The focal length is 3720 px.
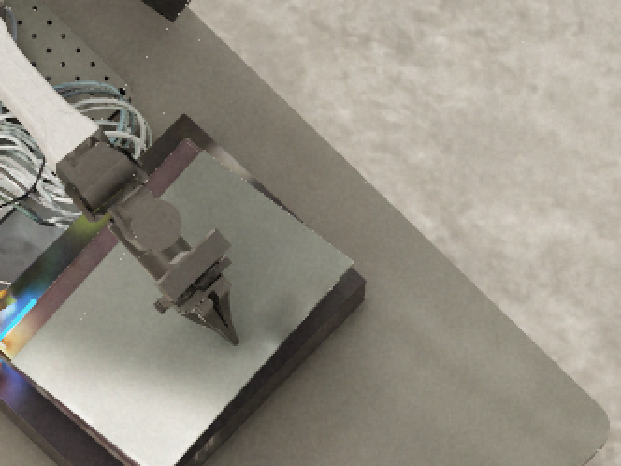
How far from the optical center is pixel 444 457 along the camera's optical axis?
4.425 meters

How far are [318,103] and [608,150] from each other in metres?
0.439

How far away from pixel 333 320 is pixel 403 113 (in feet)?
3.931

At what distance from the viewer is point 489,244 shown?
217.32 inches

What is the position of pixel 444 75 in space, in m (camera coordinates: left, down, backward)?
(-0.201, -0.236, -5.589)

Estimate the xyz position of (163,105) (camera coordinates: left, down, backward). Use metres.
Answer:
(0.179, -0.155, -4.542)

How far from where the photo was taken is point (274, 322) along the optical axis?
4276 mm

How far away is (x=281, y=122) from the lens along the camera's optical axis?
4.537 m

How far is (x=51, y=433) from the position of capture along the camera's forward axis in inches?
170.59

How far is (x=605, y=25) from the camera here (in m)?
5.618

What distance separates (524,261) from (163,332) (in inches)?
51.81

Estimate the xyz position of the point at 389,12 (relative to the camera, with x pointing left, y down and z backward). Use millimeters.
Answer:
(-120, -332, -5613)

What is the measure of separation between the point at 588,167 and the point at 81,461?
4.771 ft

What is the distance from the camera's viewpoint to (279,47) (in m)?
5.592

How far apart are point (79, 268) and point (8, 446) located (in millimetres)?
243

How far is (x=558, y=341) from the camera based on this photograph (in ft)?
17.988

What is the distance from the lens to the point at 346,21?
5.607 meters
